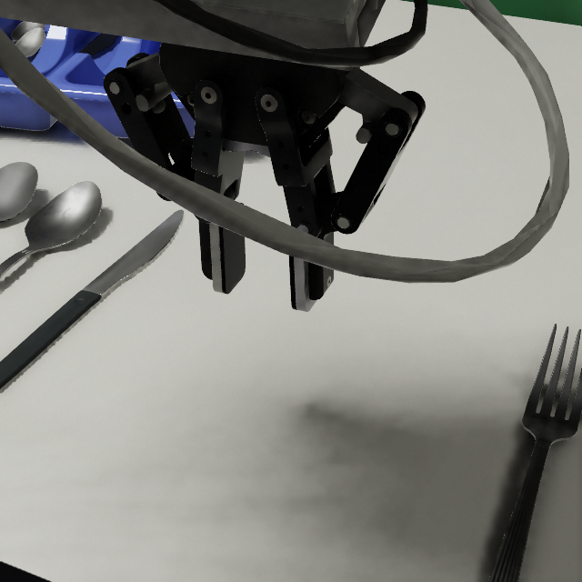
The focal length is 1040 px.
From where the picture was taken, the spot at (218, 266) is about 46 cm away.
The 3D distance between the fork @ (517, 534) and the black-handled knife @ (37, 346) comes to 26 cm.
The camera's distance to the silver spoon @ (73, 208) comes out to 66 cm.
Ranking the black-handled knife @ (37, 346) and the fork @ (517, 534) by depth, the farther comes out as the black-handled knife.
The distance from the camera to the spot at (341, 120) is 78 cm.
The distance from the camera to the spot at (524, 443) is 48 cm.
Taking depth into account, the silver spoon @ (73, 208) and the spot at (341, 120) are 23 cm apart.
